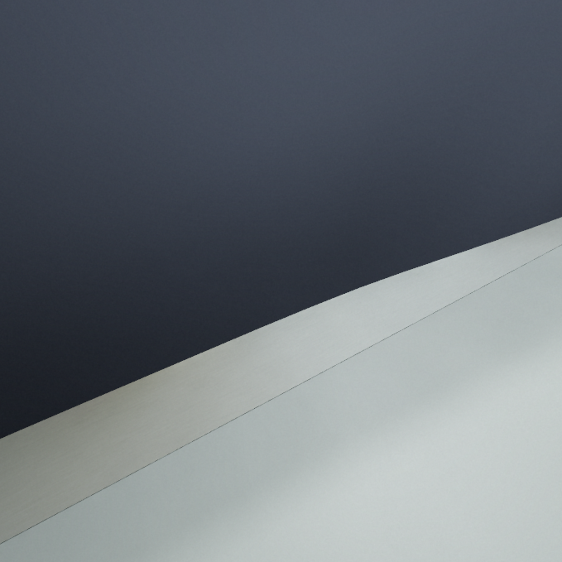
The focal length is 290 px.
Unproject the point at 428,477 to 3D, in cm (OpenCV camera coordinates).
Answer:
(19.4, 25.8, 37.3)

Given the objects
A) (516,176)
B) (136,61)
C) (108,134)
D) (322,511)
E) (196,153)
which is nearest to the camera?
(136,61)

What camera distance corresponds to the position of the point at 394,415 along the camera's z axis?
433mm

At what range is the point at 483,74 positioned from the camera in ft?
1.28

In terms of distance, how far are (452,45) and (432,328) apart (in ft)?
1.37

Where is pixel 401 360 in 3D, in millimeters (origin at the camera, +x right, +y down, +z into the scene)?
(206, 137, 493)

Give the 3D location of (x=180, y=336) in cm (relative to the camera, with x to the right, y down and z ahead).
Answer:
(-17.2, 9.6, 50.6)

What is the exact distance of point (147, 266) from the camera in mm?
386

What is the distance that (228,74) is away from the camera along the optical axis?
28.8 cm

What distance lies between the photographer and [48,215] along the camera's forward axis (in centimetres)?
30.2

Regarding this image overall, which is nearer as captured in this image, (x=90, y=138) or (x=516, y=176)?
(x=90, y=138)

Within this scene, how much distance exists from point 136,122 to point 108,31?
0.212 ft

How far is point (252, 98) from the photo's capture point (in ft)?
1.01

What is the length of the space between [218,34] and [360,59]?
6.16 inches

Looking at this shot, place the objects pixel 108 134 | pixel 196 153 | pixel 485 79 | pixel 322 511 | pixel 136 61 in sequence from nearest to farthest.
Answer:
pixel 136 61
pixel 108 134
pixel 196 153
pixel 322 511
pixel 485 79

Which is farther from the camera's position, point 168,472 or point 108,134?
point 168,472

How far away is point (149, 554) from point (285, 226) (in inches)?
18.13

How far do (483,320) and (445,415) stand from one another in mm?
207

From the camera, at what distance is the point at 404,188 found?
1.555 ft

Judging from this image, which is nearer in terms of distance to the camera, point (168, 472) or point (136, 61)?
point (136, 61)

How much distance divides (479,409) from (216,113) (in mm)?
524

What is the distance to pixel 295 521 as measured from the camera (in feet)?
1.19

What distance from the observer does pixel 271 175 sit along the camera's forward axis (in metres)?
0.37
